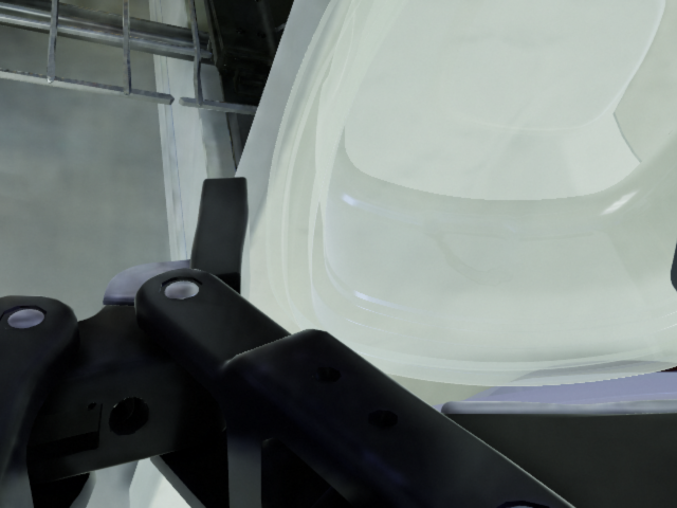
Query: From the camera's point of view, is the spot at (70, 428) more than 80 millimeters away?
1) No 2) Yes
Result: 2
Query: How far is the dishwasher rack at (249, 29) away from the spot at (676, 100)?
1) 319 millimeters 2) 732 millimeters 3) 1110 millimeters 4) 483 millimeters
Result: 1
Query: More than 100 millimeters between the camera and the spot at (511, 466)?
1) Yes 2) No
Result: 2
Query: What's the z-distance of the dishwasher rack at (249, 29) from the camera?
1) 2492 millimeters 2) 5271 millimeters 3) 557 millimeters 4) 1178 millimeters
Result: 3
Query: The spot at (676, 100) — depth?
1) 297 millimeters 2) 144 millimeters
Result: 1
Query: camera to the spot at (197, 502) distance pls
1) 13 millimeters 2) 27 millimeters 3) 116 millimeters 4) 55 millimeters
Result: 3
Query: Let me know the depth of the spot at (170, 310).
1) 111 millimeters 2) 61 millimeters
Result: 1
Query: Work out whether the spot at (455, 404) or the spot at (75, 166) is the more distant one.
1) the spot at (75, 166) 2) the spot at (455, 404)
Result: 1
